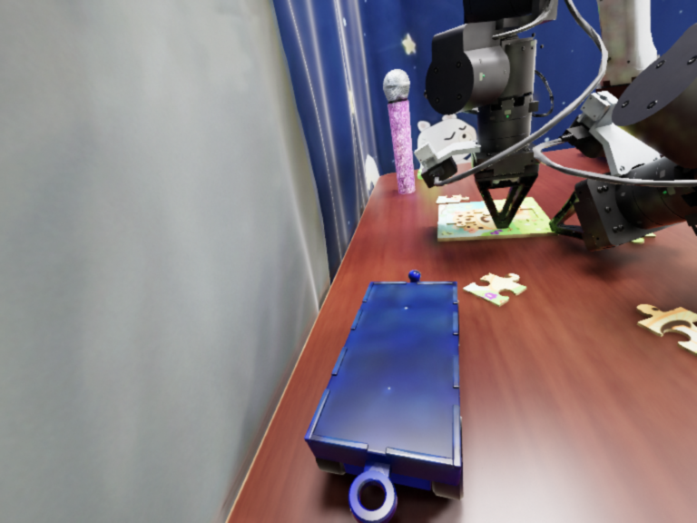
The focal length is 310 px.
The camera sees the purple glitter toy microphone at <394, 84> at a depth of 0.568 metres.
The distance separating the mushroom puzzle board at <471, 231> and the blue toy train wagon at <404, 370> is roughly 0.303 metres.
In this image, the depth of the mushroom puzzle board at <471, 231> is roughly 0.431 metres.
